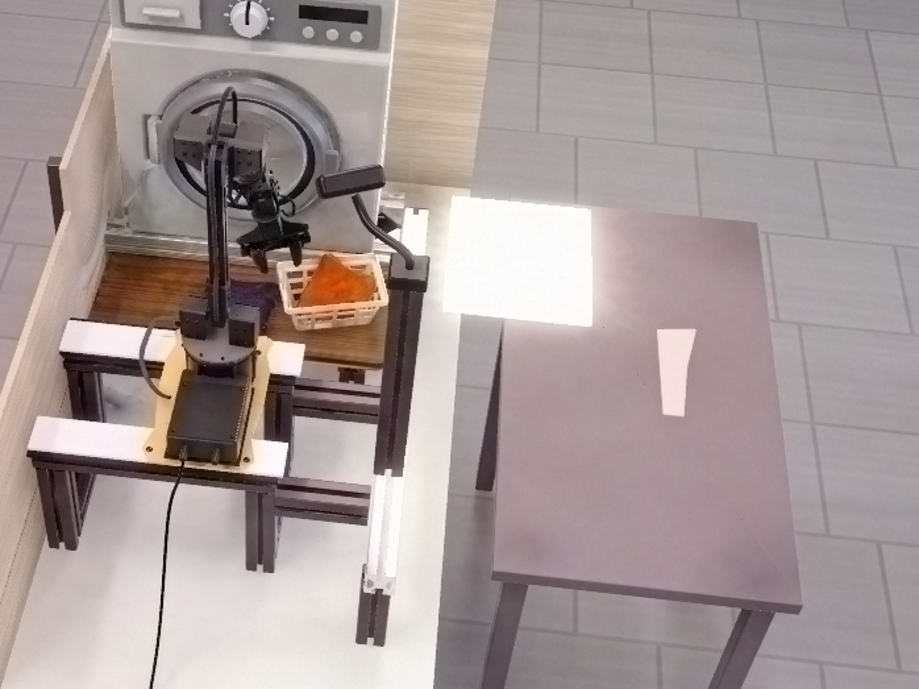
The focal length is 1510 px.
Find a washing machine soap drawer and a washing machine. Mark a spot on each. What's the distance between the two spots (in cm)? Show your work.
Washing machine soap drawer: at (150, 1), depth ~ 197.9 cm
Washing machine: at (310, 36), depth ~ 199.0 cm
Offset in the image plane ~ 21.3 cm
Depth offset = 199.0 - 197.9 = 1.1 cm
Total distance = sqrt(offset in the image plane**2 + depth offset**2) = sqrt(21.3**2 + 1.1**2) = 21.3 cm
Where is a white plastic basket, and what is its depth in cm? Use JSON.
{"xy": [287, 295], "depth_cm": 218.8}
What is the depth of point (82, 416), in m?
2.14
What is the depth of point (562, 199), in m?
3.74
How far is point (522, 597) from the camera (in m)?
2.15
